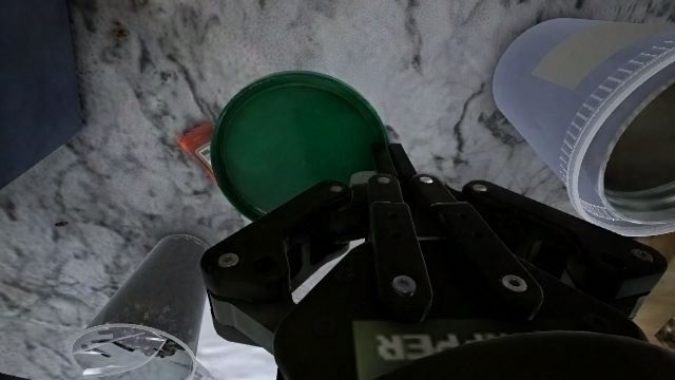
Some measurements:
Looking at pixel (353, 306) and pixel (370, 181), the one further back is pixel (370, 181).
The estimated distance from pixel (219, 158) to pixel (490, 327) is 0.14 m.
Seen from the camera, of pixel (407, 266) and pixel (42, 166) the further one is pixel (42, 166).
